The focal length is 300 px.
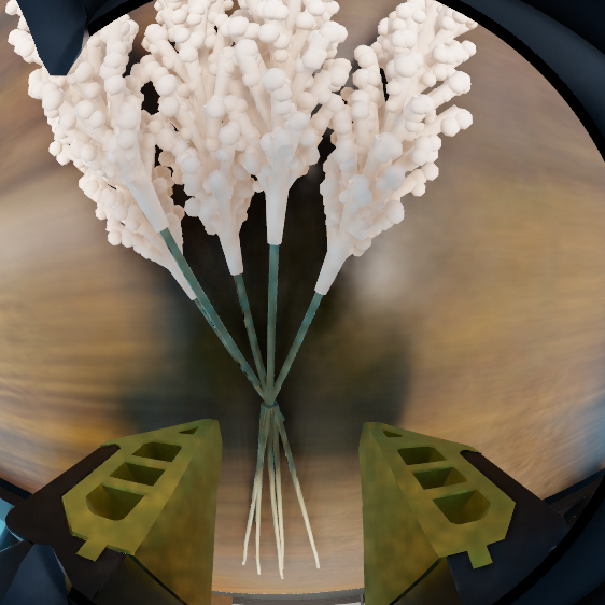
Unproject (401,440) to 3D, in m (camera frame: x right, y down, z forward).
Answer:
(0.027, 0.037, 0.074)

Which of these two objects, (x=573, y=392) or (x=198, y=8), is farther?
(x=573, y=392)

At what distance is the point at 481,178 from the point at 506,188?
0.01 m

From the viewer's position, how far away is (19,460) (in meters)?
0.12

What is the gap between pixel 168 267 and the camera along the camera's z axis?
70 millimetres

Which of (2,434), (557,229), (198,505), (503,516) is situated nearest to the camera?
(503,516)

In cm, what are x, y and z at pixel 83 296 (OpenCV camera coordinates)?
(-7.2, -0.2, 8.2)

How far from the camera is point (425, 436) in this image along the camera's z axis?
75 millimetres

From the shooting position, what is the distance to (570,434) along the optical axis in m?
0.13

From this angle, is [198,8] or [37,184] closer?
[198,8]

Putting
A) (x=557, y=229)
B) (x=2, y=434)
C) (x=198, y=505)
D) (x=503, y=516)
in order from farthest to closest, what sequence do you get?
(x=2, y=434) > (x=557, y=229) > (x=198, y=505) > (x=503, y=516)

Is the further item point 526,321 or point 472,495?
point 526,321

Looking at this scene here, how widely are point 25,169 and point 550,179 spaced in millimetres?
179

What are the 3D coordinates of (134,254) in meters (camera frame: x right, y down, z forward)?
(-0.049, -0.014, 0.079)

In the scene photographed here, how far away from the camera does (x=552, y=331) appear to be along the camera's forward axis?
96 mm

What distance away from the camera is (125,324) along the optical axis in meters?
0.09

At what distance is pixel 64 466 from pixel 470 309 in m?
0.21

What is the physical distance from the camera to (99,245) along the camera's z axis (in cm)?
7.7

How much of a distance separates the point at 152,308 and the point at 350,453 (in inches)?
3.59

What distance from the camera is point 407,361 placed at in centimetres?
9.6

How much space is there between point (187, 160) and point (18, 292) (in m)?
0.09

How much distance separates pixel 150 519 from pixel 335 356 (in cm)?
6.9

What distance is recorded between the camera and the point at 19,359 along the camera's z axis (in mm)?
89
